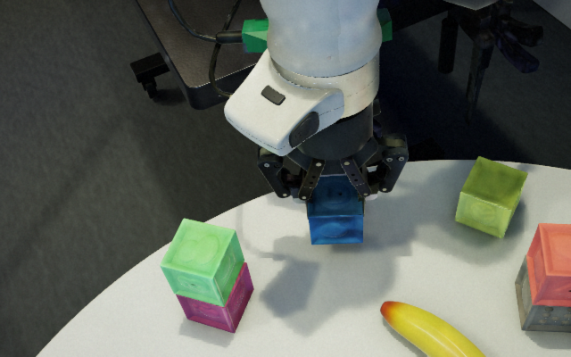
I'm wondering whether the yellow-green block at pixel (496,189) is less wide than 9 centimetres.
Yes
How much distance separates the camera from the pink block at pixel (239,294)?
About 64.7 centimetres
